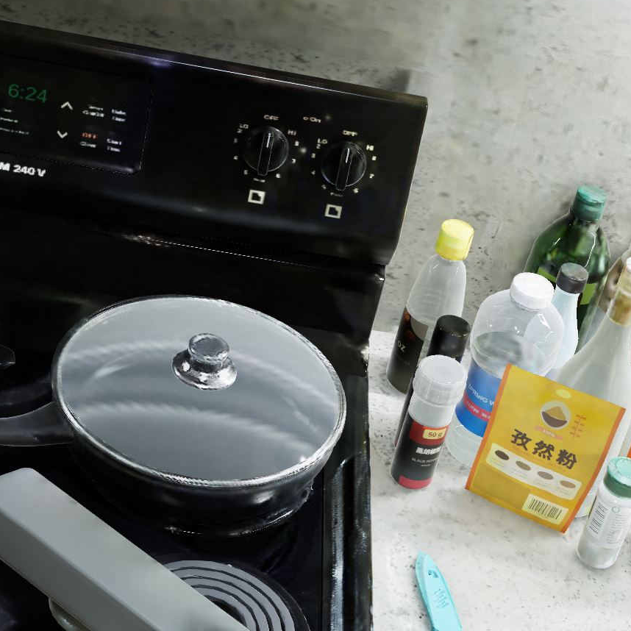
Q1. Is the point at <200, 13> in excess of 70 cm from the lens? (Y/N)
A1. Y

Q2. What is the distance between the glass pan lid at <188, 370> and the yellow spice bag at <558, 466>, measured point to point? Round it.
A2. Roughly 38 cm.

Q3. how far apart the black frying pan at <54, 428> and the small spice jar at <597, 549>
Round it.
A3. Close to 54 cm.

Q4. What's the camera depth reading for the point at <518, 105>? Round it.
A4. Around 189 cm.

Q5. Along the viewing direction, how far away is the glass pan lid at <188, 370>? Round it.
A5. Around 169 cm.

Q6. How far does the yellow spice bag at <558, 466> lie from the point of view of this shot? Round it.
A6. It's roughly 181 cm from the lens.

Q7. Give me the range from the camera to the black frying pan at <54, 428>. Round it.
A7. Estimated at 163 cm.

